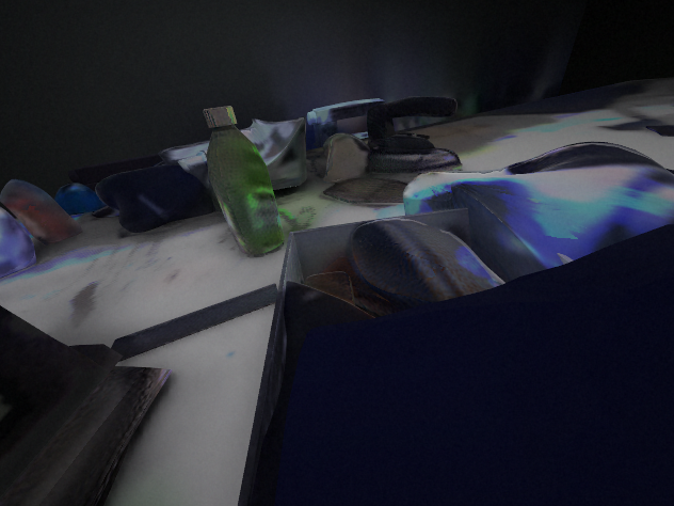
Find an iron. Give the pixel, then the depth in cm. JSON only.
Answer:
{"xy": [383, 156], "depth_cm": 57.3}

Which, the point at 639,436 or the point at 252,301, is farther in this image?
the point at 252,301

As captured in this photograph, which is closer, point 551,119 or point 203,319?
point 203,319

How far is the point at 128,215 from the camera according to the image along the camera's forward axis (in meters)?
0.453

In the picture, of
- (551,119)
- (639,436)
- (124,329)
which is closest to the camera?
(639,436)

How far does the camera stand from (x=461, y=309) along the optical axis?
0.084m

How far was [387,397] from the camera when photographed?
6.4 centimetres

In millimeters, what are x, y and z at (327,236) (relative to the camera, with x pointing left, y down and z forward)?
(8, -14, 202)

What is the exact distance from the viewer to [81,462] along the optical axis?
0.131 metres

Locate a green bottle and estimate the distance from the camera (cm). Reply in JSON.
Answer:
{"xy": [240, 183], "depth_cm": 27.9}

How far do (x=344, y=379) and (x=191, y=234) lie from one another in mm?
441

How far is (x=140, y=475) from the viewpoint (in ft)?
0.465

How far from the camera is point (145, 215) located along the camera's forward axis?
43.6 cm

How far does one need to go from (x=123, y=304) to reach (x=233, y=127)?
23.9 centimetres

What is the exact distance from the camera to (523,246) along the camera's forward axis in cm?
15.0

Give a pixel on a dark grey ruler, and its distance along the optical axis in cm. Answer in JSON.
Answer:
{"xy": [179, 328], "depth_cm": 23.4}

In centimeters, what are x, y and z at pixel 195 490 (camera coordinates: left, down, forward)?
(7.8, 13.1, 13.3)

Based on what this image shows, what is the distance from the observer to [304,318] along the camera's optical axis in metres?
0.134

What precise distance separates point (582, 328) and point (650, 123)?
3.532ft

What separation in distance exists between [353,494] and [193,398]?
17.4 centimetres
